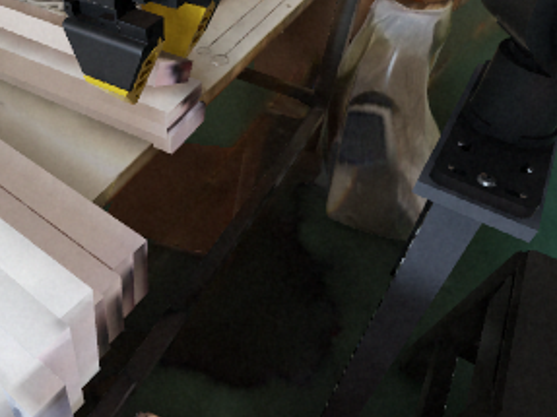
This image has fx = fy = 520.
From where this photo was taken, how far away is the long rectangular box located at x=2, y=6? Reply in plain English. The long rectangular box located at x=2, y=6 sits about 349 millimeters away.
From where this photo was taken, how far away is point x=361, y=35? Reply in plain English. Point x=361, y=35 sits about 1113 millimeters away.
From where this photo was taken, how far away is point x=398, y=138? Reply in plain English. Point x=398, y=138 sits about 1112 millimeters away.
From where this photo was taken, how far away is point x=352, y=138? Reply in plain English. Point x=352, y=138 sits about 1144 millimeters away.
